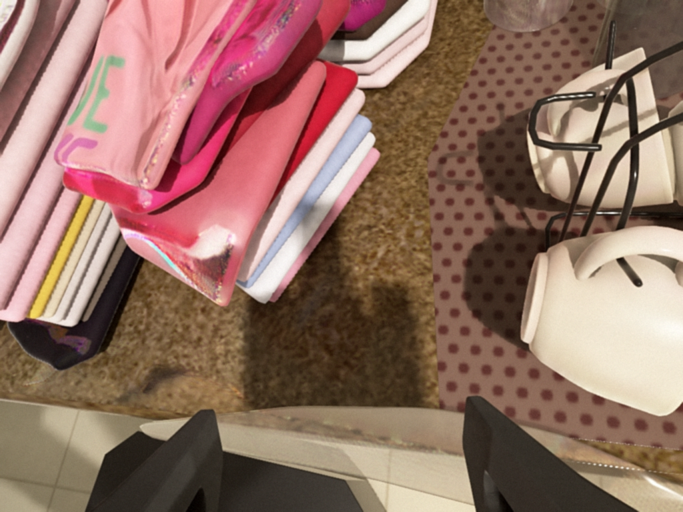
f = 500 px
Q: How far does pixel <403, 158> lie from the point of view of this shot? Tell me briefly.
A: That's 40.8 cm.
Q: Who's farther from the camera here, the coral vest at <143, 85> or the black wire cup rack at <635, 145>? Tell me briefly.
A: The coral vest is further.
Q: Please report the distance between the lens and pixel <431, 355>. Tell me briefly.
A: It's 33.8 cm away.
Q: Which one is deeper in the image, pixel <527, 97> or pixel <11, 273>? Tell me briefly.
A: Pixel <527, 97> is the farther one.
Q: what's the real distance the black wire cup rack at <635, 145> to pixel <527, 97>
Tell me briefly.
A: That's roughly 24.3 cm.
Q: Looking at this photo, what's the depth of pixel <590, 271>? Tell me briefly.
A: The camera is 19.9 cm from pixel <590, 271>.
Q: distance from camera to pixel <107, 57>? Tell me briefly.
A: Estimated at 28.3 cm.
